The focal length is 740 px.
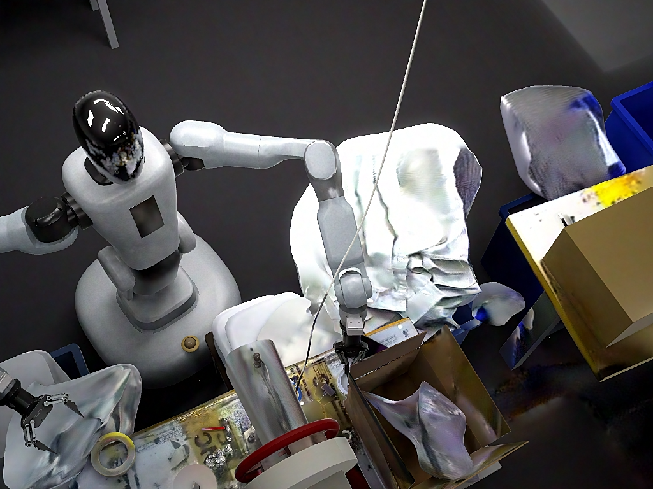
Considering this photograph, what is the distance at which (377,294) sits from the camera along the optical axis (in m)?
2.382

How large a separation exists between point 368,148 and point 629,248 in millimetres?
952

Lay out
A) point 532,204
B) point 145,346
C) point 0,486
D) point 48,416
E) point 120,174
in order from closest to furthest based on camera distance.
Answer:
point 120,174, point 48,416, point 0,486, point 145,346, point 532,204

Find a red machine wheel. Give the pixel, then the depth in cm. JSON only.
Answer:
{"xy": [252, 461], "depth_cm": 157.7}

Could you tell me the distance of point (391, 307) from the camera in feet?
7.815

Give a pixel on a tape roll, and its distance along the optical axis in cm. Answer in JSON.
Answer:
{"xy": [131, 458], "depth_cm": 197.1}

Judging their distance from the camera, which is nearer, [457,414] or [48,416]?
[457,414]

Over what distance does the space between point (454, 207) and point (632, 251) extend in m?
0.563

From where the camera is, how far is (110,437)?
6.541 feet

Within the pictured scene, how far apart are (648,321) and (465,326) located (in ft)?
1.950

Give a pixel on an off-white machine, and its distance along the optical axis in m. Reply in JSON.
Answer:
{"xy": [263, 395], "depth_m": 1.710}

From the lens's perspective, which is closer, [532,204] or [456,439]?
[456,439]

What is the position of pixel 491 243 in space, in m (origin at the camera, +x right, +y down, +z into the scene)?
(0.665, -0.004, 2.981)

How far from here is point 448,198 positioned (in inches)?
96.16

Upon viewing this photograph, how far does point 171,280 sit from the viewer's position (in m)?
2.431

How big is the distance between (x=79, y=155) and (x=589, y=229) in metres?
1.422

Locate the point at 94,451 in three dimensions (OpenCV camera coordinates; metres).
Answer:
(-0.619, 0.551, 1.975)

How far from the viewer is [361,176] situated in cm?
254.0

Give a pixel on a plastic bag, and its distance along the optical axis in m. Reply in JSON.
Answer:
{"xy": [423, 421], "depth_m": 1.830}

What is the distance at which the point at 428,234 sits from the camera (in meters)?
2.404

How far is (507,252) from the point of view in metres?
2.888
